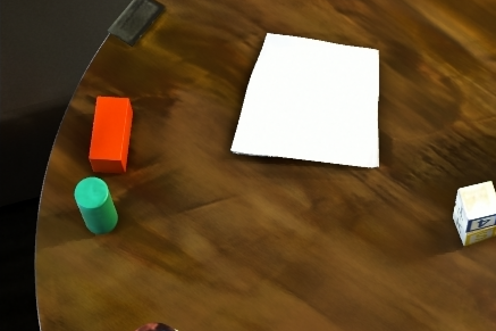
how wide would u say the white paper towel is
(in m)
0.12
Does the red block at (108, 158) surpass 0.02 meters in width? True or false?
True.
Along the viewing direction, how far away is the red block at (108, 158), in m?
1.39
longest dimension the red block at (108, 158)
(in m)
0.07
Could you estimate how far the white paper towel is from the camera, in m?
1.43
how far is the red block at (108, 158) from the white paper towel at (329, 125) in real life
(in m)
0.20
